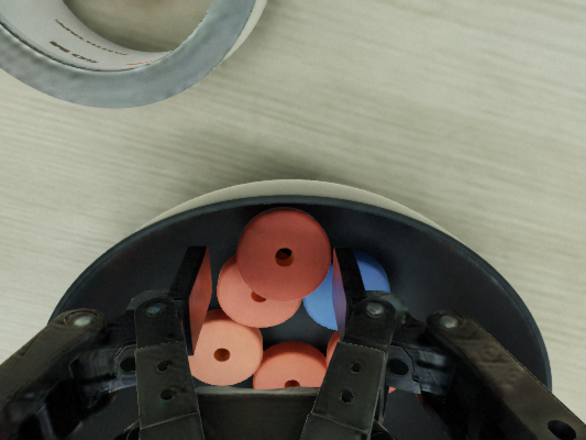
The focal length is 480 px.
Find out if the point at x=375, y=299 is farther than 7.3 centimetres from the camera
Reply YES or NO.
YES

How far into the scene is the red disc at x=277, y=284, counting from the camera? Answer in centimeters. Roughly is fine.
19 centimetres

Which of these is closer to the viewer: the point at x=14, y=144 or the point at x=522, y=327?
the point at x=522, y=327

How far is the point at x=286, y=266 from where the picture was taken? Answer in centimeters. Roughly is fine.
19 centimetres

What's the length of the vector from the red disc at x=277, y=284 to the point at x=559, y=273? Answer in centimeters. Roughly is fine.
13 centimetres

